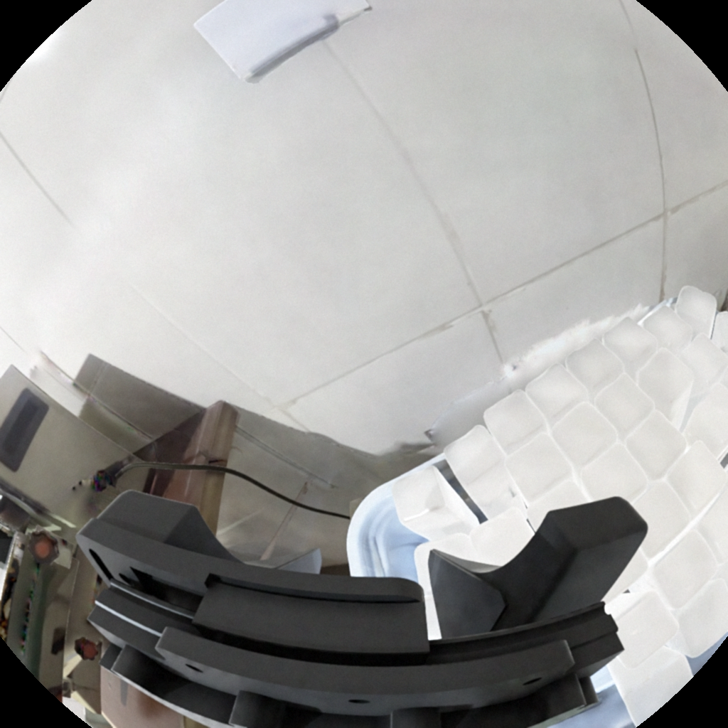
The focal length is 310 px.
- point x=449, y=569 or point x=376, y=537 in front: point x=449, y=569
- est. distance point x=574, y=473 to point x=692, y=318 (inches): 7.0
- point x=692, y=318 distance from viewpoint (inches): 6.3
